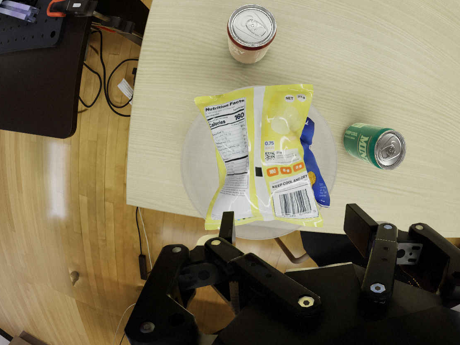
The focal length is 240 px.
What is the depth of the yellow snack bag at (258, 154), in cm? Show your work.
Actual size: about 14.2 cm
Opposite edges: (253, 87), (263, 220)
Size in the image = sqrt((263 - 253)^2 + (220 - 87)^2) = 133 px
Distance from the camera = focal length * actual size / size in the image = 240 * 14.2 / 133 = 25.6 cm
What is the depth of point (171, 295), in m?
0.079
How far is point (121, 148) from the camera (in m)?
1.068
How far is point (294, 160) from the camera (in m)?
0.243
